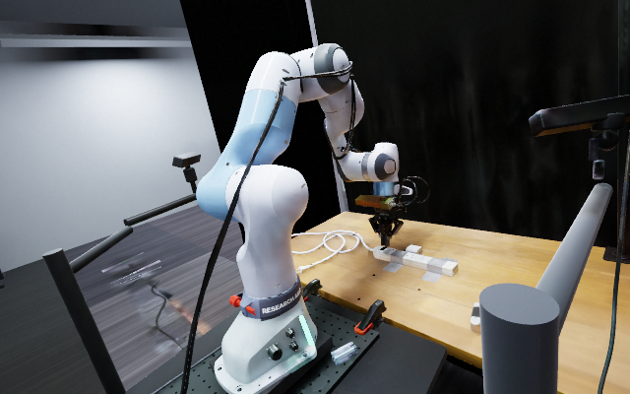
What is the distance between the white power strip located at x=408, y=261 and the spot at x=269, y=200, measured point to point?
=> ~66.1 cm
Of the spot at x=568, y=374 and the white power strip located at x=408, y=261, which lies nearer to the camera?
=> The spot at x=568, y=374
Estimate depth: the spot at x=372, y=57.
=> ~129.3 cm
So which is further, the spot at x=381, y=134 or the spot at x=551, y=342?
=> The spot at x=381, y=134
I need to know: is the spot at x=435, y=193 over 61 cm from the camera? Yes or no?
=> Yes
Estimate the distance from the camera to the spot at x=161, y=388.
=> ~65.5 cm
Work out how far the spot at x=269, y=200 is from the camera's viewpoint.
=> ~48.9 cm
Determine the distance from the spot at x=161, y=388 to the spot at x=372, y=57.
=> ~131.7 cm
